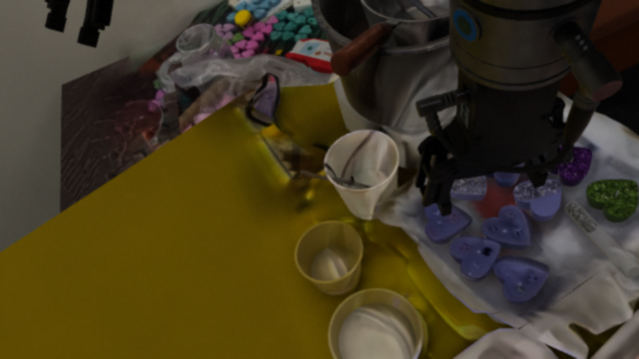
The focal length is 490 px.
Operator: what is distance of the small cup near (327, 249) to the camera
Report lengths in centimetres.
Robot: Roughly 42.7 centimeters
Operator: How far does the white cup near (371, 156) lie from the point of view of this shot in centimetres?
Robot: Roughly 44.9 centimeters
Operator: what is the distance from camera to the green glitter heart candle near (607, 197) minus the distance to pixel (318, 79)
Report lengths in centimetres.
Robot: Roughly -80.3 centimeters
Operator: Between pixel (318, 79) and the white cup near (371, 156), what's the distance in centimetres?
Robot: Roughly 77.2 centimeters
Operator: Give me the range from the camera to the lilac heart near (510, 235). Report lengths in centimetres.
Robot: Roughly 38.5 centimeters
